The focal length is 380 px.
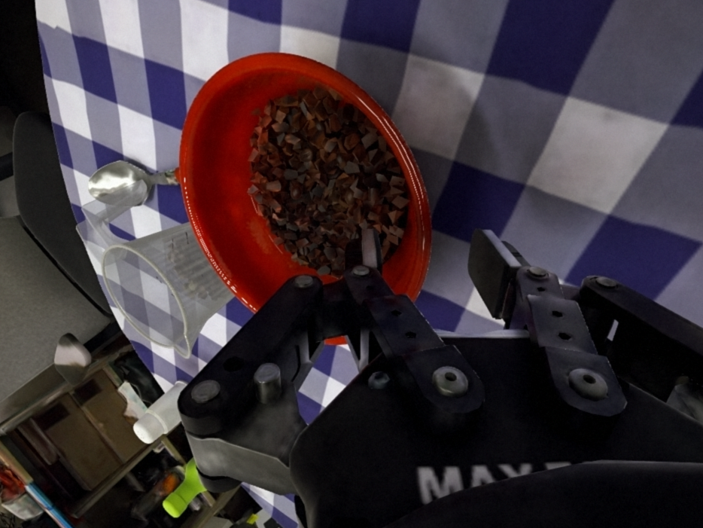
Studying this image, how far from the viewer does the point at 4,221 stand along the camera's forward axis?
1.12 metres

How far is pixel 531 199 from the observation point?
20.1 cm

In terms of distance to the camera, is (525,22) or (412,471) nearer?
(412,471)

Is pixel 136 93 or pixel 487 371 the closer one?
pixel 487 371

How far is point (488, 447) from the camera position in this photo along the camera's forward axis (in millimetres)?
68

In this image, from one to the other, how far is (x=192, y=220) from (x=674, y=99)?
257mm

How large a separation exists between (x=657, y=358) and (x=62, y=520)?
5.183 ft

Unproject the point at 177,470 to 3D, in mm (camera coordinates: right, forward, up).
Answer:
(-679, 1466, -805)

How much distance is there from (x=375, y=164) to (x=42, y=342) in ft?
4.07

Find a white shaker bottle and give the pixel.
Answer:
(162, 411)

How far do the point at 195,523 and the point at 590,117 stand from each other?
1.77 m

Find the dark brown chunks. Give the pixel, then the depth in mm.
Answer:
[370,149], 218 mm

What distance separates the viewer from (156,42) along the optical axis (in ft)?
0.90

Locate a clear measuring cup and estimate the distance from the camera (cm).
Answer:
[159, 290], 31.4 cm

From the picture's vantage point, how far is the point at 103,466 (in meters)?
1.27

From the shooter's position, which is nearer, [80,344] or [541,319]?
[541,319]

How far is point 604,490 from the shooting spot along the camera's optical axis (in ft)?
0.12

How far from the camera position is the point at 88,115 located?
1.133 feet

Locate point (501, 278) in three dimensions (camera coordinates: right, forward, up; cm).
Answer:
(5.2, 13.2, -0.5)

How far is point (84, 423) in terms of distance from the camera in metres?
1.27
